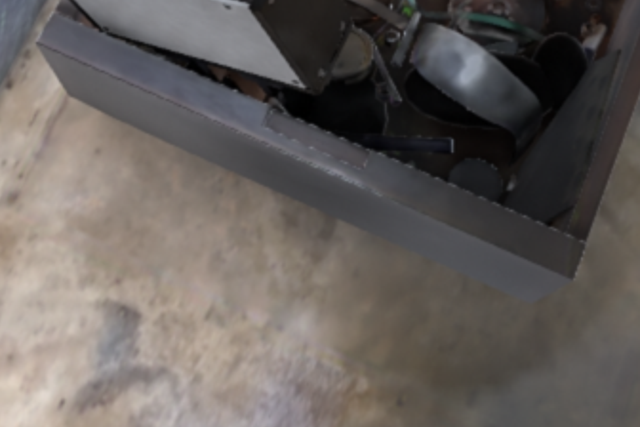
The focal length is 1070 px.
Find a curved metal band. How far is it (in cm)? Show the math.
Position in the image: (446, 67)
Endpoints: (419, 33), (533, 141)
Apparent size = √((533 - 419)² + (141 - 33)²) = 157 px
True size ≈ 9.2 cm
Distance = focal length · true size / apparent size = 1070 · 9.2 / 157 = 62.7 cm
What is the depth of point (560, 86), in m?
0.62
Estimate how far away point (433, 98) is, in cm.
62.0
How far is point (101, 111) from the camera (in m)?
0.66
